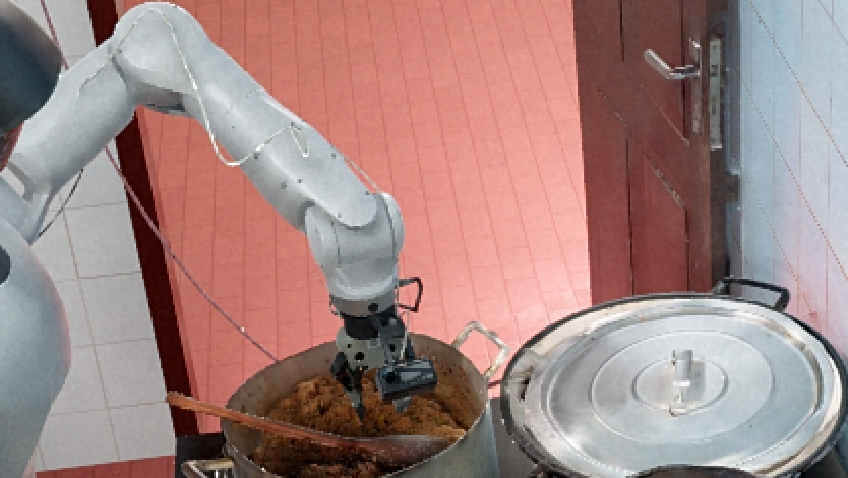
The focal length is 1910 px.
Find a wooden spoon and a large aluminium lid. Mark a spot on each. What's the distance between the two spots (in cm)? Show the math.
Wooden spoon: at (385, 452), depth: about 228.5 cm
Large aluminium lid: at (611, 430), depth: about 232.5 cm
Difference across the image: about 27.1 cm
Depth difference = 232.5 - 228.5 = 4.0 cm
Total distance = sqrt(difference across the image^2 + depth difference^2) = sqrt(27.1^2 + 4.0^2) = 27.4 cm
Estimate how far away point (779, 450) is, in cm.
226.7
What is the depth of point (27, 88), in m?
1.769
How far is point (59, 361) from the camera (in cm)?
198.1
